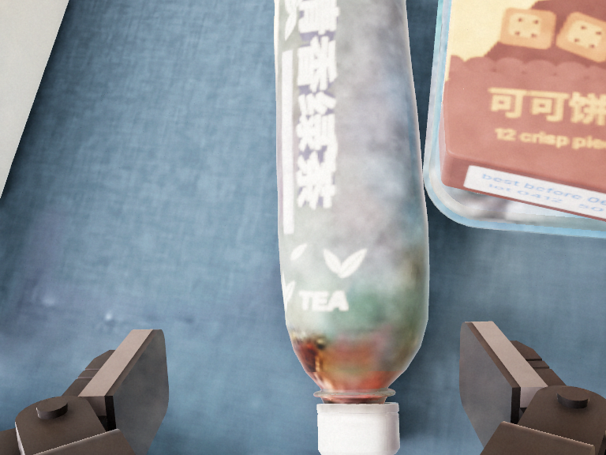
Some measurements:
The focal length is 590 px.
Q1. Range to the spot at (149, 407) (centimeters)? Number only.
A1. 13.3

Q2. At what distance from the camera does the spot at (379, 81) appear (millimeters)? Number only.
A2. 227

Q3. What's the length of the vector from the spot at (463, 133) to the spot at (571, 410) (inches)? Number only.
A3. 4.0

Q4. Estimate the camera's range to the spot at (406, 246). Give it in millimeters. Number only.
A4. 213

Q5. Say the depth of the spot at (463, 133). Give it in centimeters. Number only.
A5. 18.0

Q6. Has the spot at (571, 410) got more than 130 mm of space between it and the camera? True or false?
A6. False

